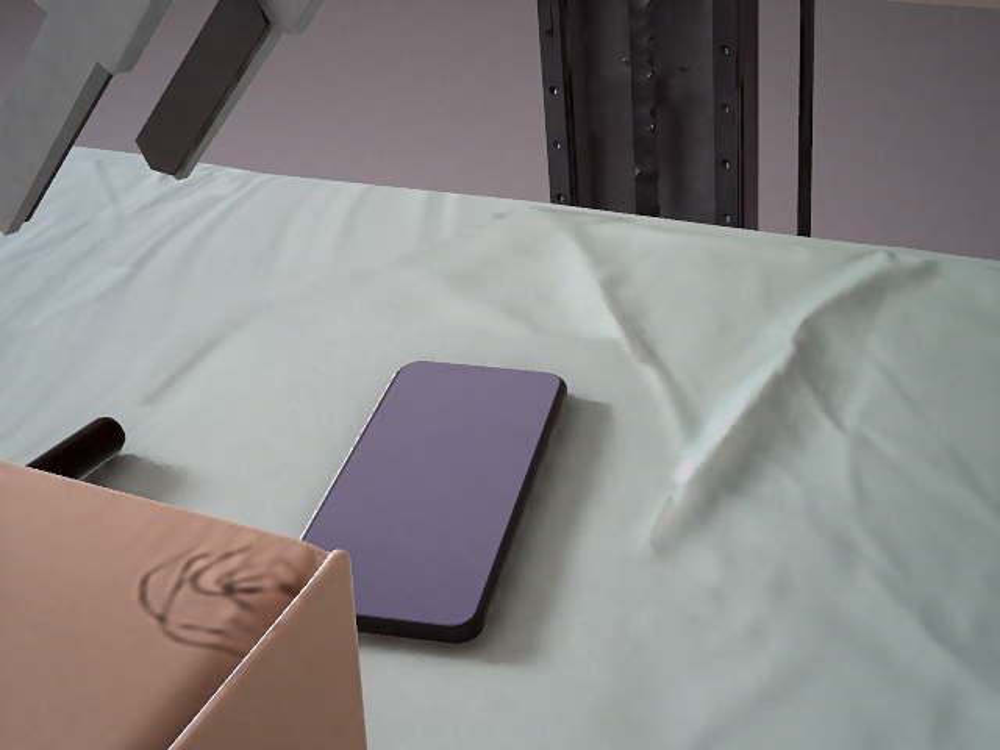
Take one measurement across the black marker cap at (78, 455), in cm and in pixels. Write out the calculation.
Actual span ≈ 1.5 cm
Endpoints: (67, 437), (90, 472)
Span in pixels = √((90 − 67)² + (472 − 437)²) = 42 px
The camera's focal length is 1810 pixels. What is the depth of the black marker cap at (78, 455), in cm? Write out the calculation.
Depth = focal length × actual span ÷ span in pixels = 1810 × 1.5 ÷ 42 = 64.6 cm
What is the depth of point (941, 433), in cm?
63.4
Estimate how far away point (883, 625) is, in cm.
55.0
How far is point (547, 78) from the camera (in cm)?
121.2
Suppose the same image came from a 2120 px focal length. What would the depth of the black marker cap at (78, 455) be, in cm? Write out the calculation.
Depth = focal length × actual span ÷ span in pixels = 2120 × 1.5 ÷ 42 = 75.7 cm
